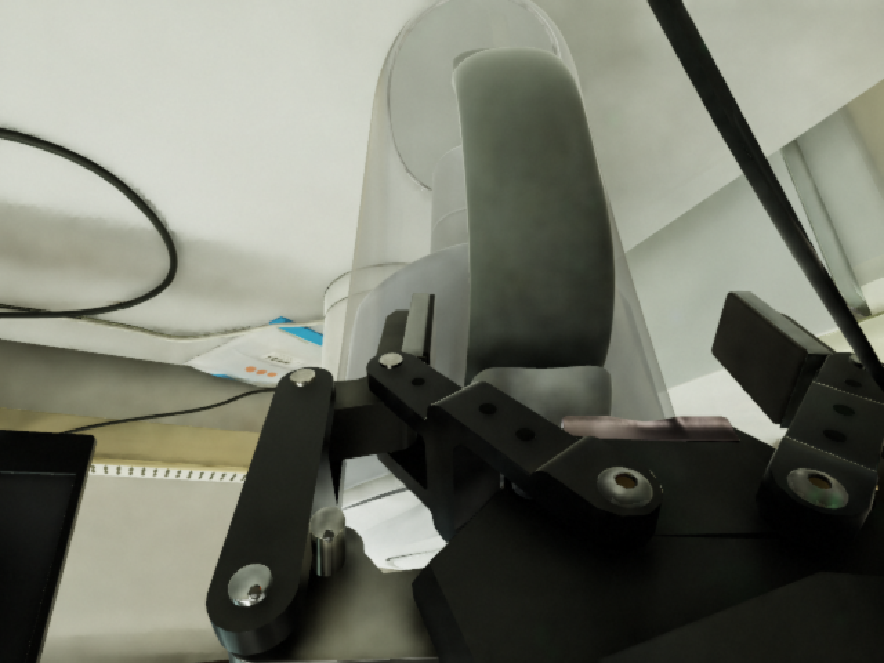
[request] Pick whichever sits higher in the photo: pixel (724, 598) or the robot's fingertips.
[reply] the robot's fingertips
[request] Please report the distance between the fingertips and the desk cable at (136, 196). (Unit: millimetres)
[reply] 356
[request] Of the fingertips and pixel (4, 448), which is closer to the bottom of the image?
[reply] pixel (4, 448)
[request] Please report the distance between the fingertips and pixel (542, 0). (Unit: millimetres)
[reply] 187
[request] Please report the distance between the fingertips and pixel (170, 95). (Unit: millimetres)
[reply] 283
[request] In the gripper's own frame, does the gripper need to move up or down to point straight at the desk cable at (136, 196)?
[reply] down
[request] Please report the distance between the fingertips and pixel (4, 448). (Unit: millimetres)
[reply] 337
